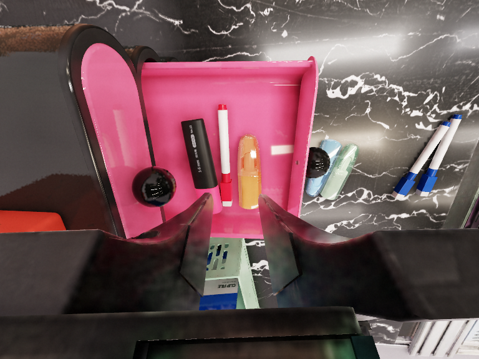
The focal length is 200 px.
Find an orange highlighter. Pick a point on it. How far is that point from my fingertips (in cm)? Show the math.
Where the fingertips would meet: at (234, 191), depth ≈ 14.3 cm
Orange highlighter: at (246, 186), depth ≈ 22.5 cm
Ahead = object depth − fingertip depth = 22.5 − 14.3 = 8.2 cm
Right of the fingertips ≈ 1.1 cm
Down from the fingertips ≈ -0.1 cm
Straight-line distance = √(ahead² + right² + down²) = √(8.2² + 1.1² + (-0.1)²) = 8.3 cm
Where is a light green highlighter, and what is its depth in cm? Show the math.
Location: (336, 179)
Edge pixels: (326, 198), (340, 173)
Span in pixels = √((340 − 326)² + (198 − 173)²) = 29 px
Physical span ≈ 4.2 cm
Distance from the camera = focal length × physical span ÷ span in pixels = 200 × 4.2 ÷ 29 = 29.0 cm
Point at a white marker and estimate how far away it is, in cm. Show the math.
Location: (224, 148)
Edge pixels: (222, 104), (225, 173)
Span in pixels = √((225 − 222)² + (173 − 104)²) = 69 px
Physical span ≈ 7.2 cm
Distance from the camera = focal length × physical span ÷ span in pixels = 200 × 7.2 ÷ 69 = 20.9 cm
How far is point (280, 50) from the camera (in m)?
0.242
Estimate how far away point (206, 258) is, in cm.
12.3
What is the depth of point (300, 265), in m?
0.071
